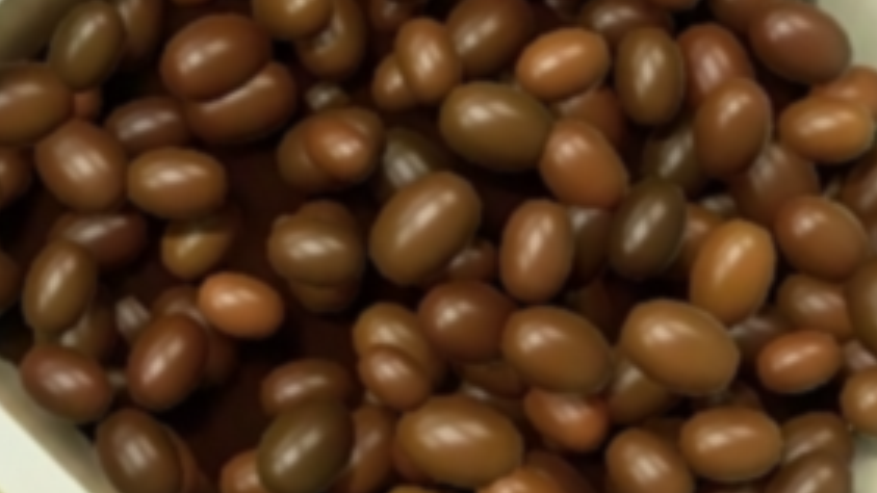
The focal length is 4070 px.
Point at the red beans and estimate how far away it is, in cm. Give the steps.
Location: (447, 251)
Edge pixels: (269, 238), (605, 251)
Span in pixels = sqrt((605 - 269)^2 + (251 - 238)^2) = 336 px
Actual span ≈ 2.5 cm
Distance = focal length * actual span / span in pixels = 4070 * 2.5 / 336 = 30.3 cm
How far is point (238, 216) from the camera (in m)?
0.298
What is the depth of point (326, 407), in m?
0.292
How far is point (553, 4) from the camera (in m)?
0.303
